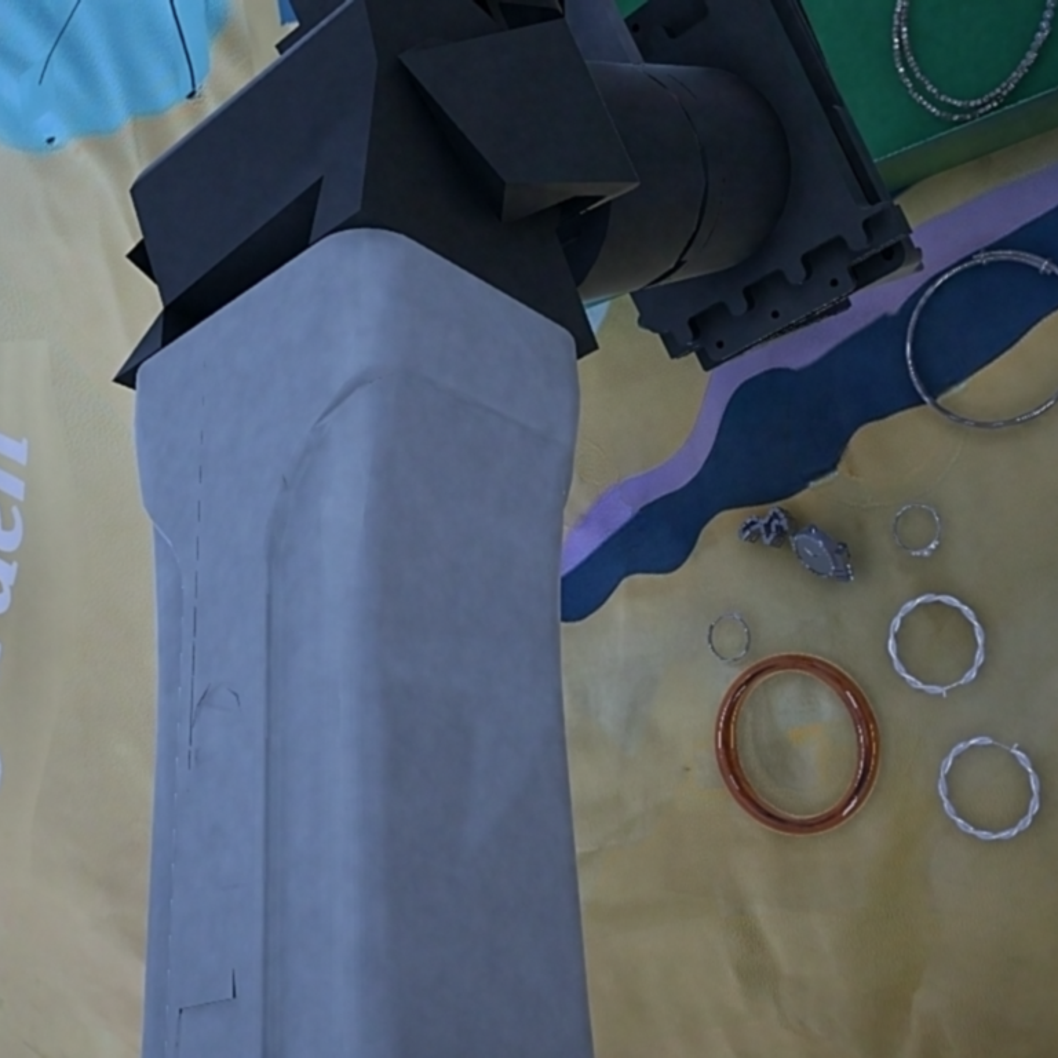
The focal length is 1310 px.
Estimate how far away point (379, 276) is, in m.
0.197
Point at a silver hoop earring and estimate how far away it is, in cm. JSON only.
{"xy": [989, 836], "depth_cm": 49.8}
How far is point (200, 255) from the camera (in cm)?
23.1
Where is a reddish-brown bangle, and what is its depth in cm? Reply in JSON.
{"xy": [806, 666], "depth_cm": 53.5}
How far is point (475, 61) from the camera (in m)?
0.230
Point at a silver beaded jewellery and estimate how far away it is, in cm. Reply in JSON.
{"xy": [1042, 36], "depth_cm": 49.1}
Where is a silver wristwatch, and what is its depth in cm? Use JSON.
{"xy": [835, 561], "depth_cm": 52.2}
